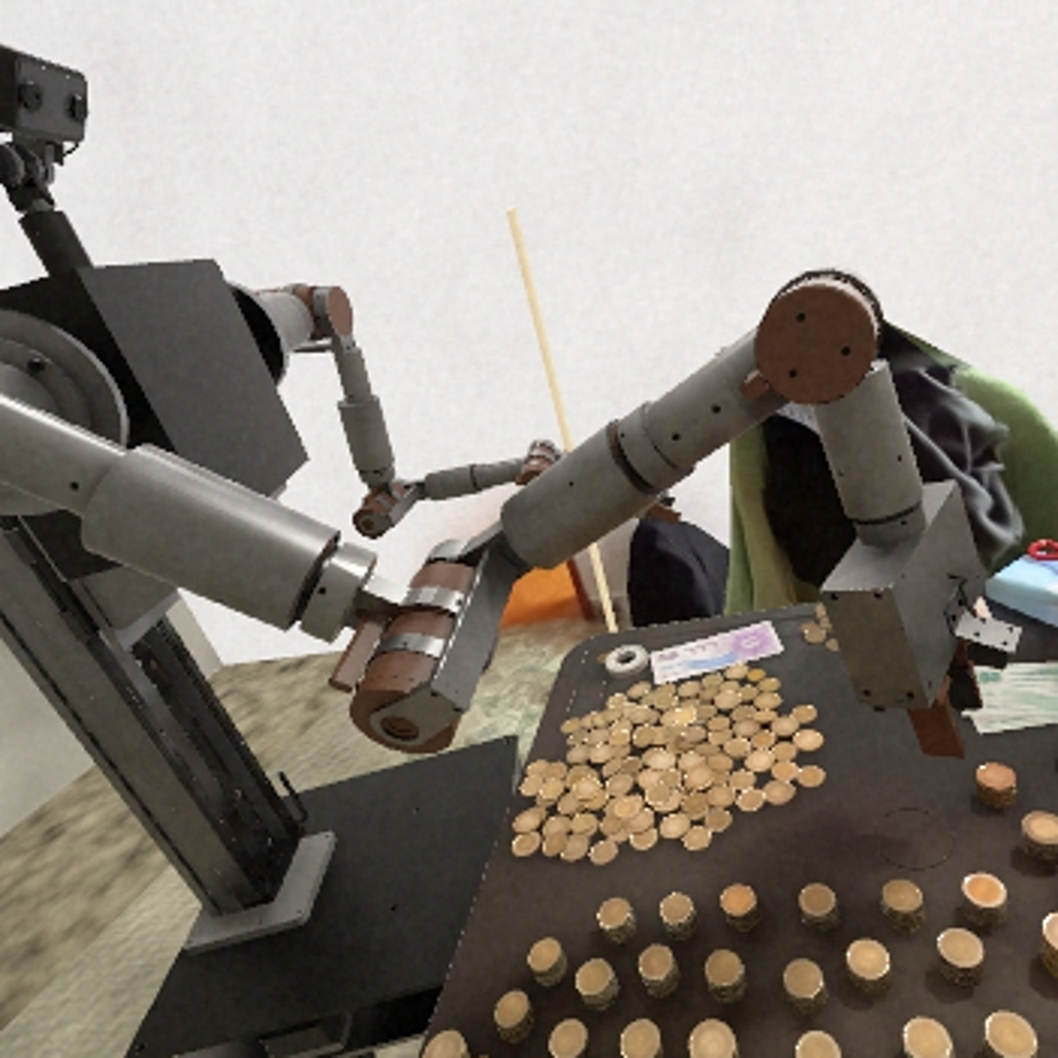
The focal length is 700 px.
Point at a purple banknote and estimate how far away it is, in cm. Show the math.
Pixel: (721, 652)
Endpoints: (654, 669), (775, 636)
Span in pixels = √((775 - 654)² + (669 - 636)²) = 125 px
Physical span ≈ 14.5 cm
Distance = focal length × physical span / span in pixels = 700 × 14.5 / 125 = 81.2 cm
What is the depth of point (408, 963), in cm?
95.0
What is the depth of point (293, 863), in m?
1.155
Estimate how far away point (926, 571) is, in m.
0.423
